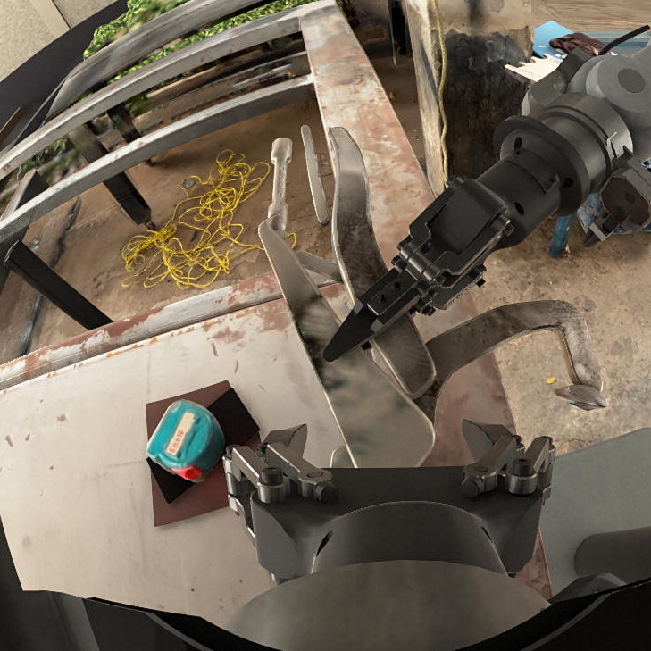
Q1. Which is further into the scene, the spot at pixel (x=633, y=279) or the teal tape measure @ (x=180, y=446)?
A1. The spot at pixel (x=633, y=279) is more distant.

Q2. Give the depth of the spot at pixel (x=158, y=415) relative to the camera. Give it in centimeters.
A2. Looks like 38.2 cm.

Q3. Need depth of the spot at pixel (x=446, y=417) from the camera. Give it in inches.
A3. The camera is 12.2 in from the spot at pixel (x=446, y=417).

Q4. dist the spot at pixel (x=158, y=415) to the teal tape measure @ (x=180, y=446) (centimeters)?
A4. It's about 8.2 cm.

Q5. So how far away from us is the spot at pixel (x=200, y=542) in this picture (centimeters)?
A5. Estimated at 31.0 cm.

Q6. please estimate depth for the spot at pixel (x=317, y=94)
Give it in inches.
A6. The spot at pixel (x=317, y=94) sits about 23.9 in away.

